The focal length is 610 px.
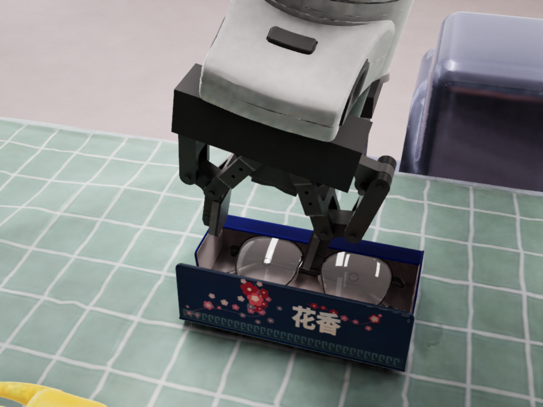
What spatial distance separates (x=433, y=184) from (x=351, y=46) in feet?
1.095

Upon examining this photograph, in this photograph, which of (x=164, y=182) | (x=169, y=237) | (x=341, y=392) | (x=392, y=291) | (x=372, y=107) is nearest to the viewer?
(x=341, y=392)

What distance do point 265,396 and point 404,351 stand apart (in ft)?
0.309

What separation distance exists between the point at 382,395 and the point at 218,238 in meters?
0.178

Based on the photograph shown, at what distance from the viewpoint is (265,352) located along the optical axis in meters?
0.420

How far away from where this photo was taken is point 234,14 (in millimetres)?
270

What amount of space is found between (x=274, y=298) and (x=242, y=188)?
7.40 inches

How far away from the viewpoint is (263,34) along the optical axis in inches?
10.40

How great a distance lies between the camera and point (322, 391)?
39.5 cm

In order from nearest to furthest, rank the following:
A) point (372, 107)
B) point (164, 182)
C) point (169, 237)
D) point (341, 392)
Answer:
point (341, 392)
point (169, 237)
point (164, 182)
point (372, 107)

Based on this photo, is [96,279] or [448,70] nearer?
[96,279]

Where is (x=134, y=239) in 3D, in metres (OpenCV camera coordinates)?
(-0.116, 0.031, 0.514)

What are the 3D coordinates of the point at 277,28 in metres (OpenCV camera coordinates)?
(0.003, -0.076, 0.264)

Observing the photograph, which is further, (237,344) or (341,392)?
(237,344)

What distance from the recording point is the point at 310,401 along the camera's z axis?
1.275ft

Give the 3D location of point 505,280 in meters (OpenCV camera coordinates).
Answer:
(0.182, 0.060, 0.472)

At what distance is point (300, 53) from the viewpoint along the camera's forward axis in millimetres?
260

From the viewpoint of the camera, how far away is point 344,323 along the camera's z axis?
1.280 feet

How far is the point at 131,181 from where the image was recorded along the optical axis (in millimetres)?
578

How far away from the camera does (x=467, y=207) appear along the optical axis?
54.5 cm

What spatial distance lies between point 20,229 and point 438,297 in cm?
35.1
